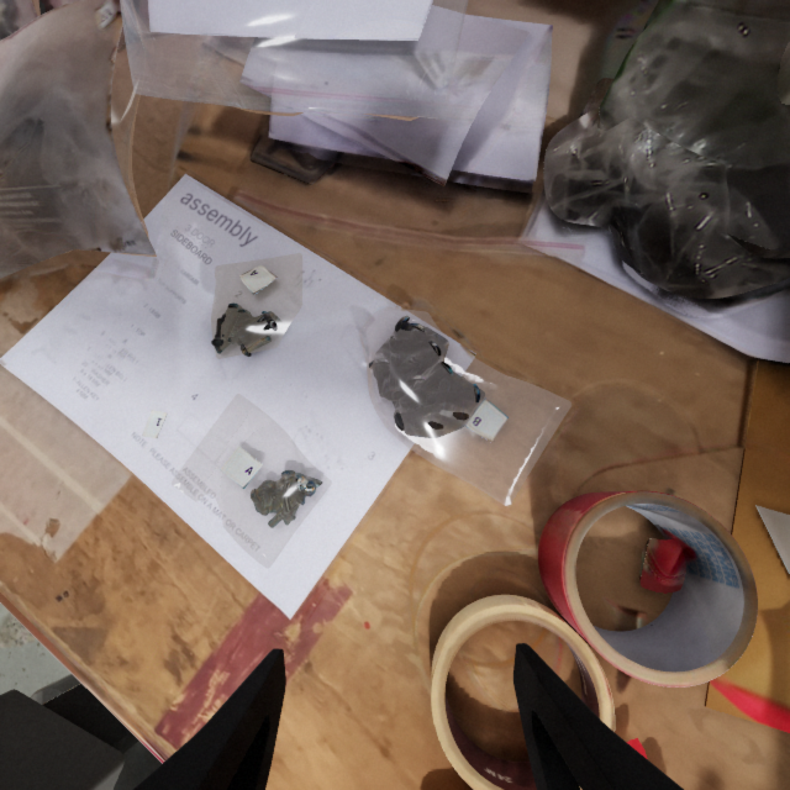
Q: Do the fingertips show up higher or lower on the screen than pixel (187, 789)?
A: Higher.
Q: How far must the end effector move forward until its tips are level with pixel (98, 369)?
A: 20.8 cm.
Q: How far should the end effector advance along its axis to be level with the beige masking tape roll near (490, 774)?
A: 5.7 cm.
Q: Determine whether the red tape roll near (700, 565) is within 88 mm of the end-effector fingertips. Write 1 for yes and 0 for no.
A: 0
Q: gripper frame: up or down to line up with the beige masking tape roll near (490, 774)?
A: Down.
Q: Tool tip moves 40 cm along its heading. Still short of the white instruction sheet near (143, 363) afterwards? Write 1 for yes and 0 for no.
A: 0
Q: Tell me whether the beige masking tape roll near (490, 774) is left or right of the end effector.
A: Right.
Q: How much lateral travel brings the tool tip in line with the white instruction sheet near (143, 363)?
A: 19.5 cm to the left.
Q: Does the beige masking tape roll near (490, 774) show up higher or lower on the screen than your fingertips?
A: Lower.
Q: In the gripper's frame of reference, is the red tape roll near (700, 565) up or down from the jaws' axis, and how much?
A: 4.0 cm down.
